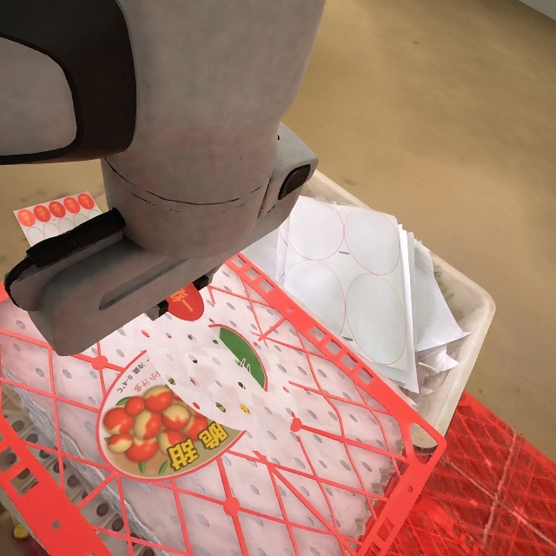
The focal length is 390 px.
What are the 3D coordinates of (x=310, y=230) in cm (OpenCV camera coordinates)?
(6.0, -8.7, 71.1)

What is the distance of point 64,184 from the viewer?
1.023 m

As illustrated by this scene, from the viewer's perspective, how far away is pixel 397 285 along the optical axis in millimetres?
701

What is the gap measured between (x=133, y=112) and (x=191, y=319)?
0.213m

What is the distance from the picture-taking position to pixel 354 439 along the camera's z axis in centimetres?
37.2

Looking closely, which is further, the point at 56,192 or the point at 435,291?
the point at 56,192

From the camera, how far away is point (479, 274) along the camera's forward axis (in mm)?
1205

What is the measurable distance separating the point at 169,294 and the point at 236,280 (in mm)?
172

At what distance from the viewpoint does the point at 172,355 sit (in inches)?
14.43

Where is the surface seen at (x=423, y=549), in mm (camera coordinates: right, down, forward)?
(199, 372, 532)

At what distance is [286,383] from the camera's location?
15.03 inches

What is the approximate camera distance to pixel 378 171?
138.2 cm

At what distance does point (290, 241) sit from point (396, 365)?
0.272 metres

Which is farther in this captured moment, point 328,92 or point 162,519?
point 328,92

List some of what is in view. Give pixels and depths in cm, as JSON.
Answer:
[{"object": "red plastic lattice crate lid", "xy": [47, 499], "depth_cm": 28.4}, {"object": "white perforated sheet", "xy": [320, 407], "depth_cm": 37.8}, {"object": "label backing sheet", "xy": [413, 340], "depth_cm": 66.7}]

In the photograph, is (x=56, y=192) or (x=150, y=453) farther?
(x=56, y=192)

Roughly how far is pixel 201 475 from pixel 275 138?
10.76 inches

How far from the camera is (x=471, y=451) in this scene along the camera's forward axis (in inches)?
29.76
